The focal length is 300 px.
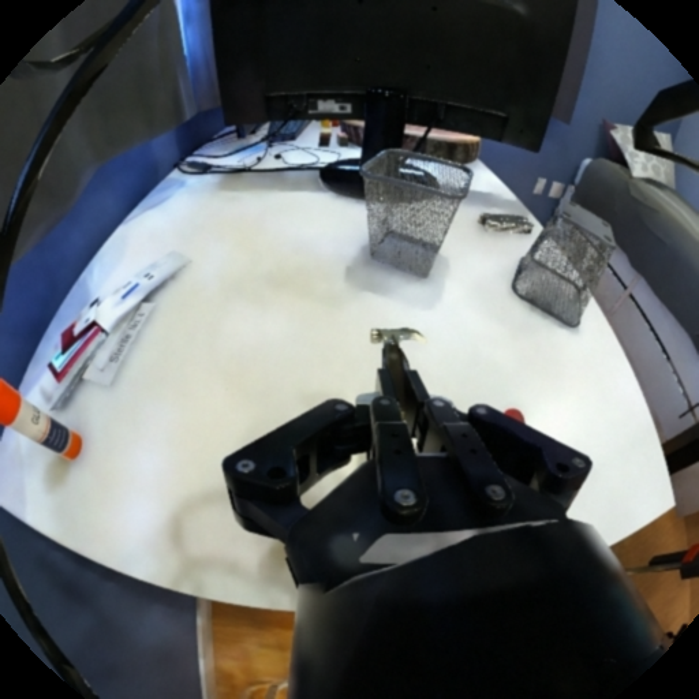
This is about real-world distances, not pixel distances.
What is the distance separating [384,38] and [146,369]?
502 millimetres

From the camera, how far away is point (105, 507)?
16.0cm

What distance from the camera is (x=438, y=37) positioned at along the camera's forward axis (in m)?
0.240

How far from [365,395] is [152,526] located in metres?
0.185

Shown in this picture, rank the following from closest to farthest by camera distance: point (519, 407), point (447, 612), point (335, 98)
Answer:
point (447, 612), point (519, 407), point (335, 98)

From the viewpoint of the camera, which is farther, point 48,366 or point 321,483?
point 48,366

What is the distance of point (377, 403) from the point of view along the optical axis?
121 millimetres

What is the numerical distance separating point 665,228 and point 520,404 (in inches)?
62.25

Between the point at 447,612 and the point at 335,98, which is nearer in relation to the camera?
the point at 447,612

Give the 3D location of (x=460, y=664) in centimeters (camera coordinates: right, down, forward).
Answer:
(1.2, 3.5, 1.8)

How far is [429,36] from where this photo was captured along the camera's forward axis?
241mm

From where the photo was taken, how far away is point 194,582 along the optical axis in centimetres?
14.1

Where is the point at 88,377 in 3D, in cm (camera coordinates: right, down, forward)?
(-26.4, 2.8, 22.3)

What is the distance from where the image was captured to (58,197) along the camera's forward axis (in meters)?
0.172

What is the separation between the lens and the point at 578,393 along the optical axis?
0.761 feet

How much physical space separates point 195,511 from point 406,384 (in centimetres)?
16.7

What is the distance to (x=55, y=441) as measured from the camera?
15.3 cm

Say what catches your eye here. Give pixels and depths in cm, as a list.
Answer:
- gray mesh pen holder [396, 265]: 32.0 cm
- glue stick [29, 428]: 12.7 cm
- flat rectangular packet [94, 341]: 24.5 cm
- white printed strip [123, 348]: 24.5 cm
